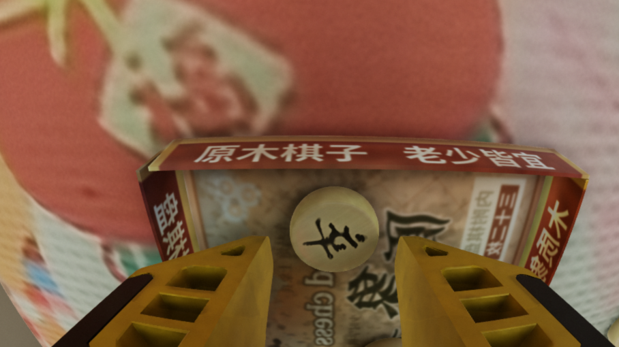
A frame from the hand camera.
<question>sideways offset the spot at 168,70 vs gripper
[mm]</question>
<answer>Roughly 49 mm left for the spot at 168,70.</answer>
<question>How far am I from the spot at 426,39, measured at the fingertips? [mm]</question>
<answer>It's 64 mm.</answer>
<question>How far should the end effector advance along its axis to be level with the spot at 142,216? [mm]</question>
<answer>15 mm ahead.</answer>
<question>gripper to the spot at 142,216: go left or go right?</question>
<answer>Should be left.</answer>
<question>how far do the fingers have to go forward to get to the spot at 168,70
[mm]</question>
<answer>Approx. 23 mm.</answer>
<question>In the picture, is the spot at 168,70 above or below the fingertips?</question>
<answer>The spot at 168,70 appears above the fingertips in the picture.</answer>
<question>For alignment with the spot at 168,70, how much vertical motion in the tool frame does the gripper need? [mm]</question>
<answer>47 mm up in the tool frame.</answer>
